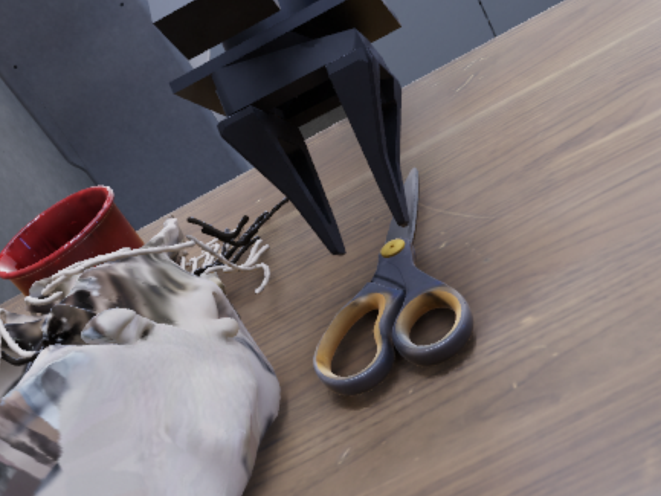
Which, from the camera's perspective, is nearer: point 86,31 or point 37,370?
point 37,370

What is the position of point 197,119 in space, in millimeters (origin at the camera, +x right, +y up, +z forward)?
(-150, 145, 1007)

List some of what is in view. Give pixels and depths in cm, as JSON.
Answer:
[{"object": "scissors", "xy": [400, 301], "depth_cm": 45.3}]

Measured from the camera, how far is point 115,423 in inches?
14.59

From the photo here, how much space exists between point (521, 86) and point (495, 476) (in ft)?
1.07

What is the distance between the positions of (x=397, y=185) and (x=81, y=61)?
0.65 meters

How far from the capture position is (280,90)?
395mm

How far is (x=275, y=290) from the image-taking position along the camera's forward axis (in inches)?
21.46

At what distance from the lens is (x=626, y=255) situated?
406 mm

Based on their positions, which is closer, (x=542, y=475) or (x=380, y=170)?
(x=542, y=475)

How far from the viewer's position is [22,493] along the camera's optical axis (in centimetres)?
34.9

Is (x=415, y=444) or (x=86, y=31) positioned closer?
(x=415, y=444)

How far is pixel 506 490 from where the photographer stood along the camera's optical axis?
336mm

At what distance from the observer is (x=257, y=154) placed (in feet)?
1.31

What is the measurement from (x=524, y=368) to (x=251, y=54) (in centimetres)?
18.5

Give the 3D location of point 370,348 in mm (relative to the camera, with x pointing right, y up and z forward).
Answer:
(20, -51, 450)

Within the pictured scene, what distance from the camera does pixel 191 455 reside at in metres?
0.39

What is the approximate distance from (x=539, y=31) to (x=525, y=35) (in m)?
0.01
